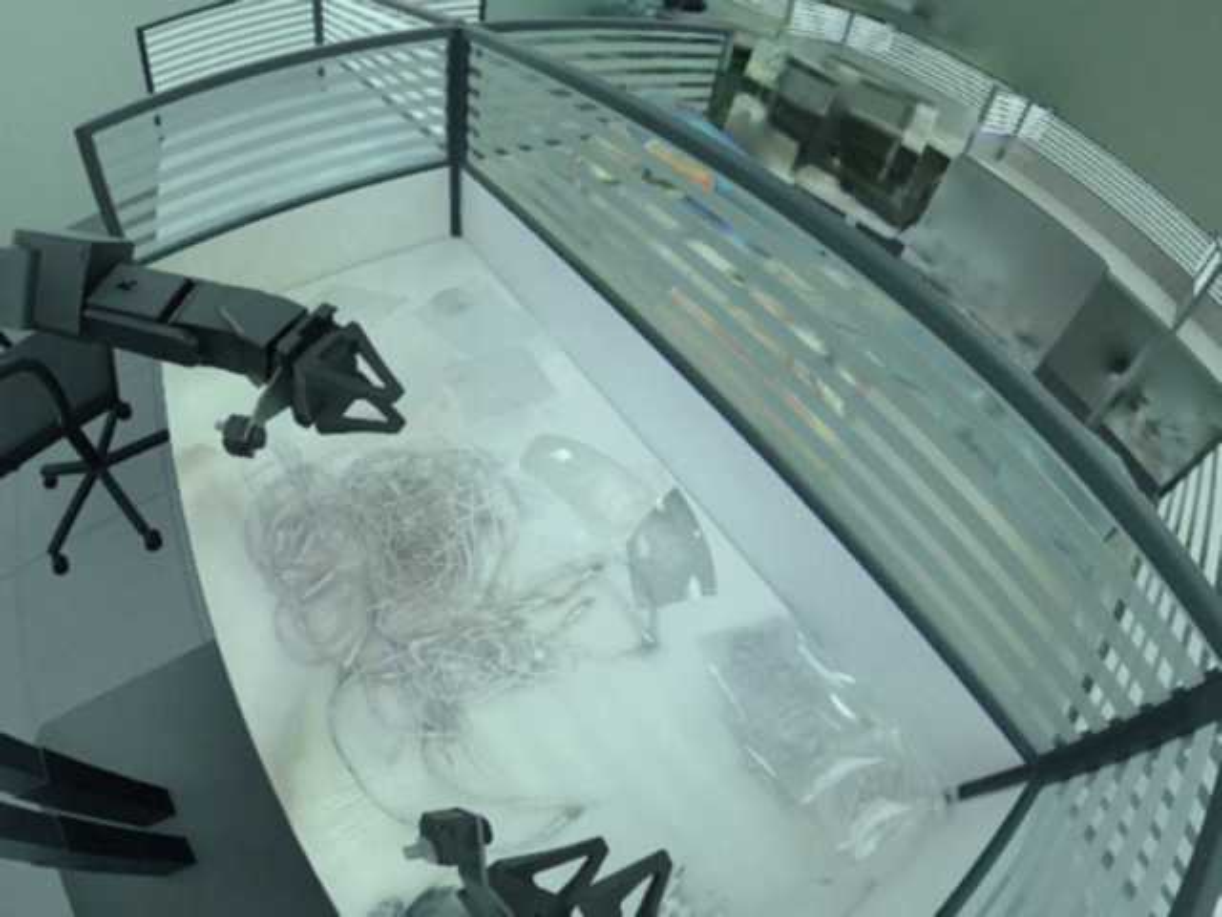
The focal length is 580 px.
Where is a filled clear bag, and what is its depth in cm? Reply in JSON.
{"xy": [812, 738], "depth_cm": 41.9}
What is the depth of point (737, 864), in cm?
40.1
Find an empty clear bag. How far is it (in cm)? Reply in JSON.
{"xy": [518, 388], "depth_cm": 68.6}
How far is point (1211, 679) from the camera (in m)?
0.203
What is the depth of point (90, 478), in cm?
114.9
